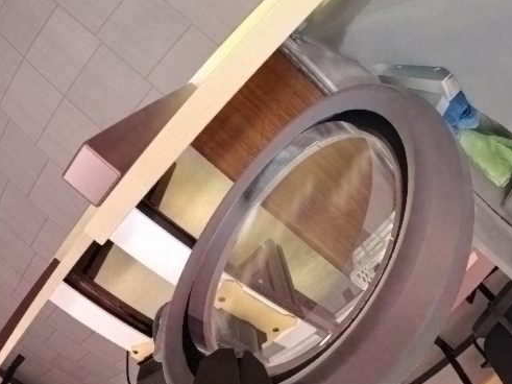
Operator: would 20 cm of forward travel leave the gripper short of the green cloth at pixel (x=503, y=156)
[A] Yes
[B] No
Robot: B
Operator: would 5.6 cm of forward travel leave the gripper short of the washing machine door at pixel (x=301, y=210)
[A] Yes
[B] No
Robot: A
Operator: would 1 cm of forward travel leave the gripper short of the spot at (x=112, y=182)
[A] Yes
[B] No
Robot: A
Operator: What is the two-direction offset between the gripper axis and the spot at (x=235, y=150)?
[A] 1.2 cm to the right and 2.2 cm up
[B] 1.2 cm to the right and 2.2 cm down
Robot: B
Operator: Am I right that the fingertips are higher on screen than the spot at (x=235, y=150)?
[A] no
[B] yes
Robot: A
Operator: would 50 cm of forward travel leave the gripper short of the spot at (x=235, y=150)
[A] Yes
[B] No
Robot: B
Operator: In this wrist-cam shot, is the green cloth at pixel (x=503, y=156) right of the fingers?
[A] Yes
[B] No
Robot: A
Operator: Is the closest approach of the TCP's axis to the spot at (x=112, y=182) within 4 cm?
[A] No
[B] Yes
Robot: A
